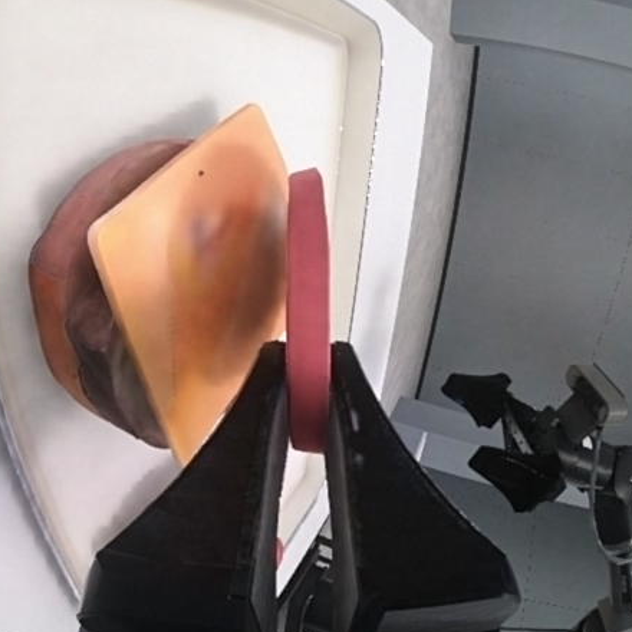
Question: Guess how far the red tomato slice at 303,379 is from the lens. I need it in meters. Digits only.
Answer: 0.092

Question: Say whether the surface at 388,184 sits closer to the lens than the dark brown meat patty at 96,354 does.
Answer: no

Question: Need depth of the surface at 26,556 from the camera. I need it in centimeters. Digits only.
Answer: 12.5

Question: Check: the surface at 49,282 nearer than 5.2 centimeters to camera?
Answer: no

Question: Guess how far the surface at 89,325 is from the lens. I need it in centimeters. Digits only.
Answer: 9.8

